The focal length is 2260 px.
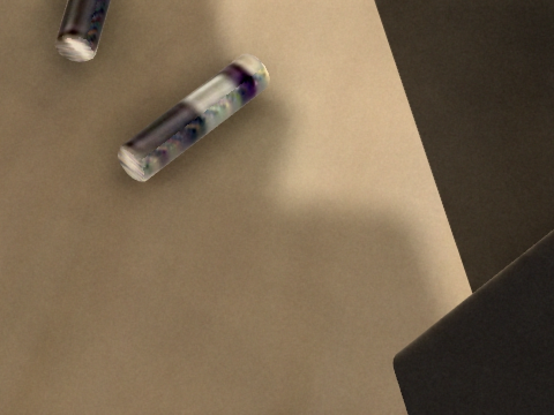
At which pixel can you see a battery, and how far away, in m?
(239, 78), 0.552 m

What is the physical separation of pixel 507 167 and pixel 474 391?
39 mm

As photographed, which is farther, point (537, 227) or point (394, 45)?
point (394, 45)

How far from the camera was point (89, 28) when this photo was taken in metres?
0.554

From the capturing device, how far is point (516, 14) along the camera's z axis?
0.299m

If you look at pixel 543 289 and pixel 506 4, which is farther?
pixel 506 4

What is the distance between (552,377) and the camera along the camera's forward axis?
270 mm

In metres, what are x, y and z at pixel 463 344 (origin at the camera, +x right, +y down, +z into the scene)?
(0.023, 0.017, 0.283)

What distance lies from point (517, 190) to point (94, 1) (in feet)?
0.884

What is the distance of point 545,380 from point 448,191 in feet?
0.201

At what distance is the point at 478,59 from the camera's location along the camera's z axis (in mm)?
312

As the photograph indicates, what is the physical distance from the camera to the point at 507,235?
0.309 m

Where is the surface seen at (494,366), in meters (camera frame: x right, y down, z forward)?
(0.027, 0.020, 0.278)

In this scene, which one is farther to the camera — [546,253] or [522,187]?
[522,187]

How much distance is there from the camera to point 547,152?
0.294m

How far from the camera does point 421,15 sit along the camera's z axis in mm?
329

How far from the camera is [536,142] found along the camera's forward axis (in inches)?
11.70

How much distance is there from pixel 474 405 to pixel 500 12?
0.056 meters
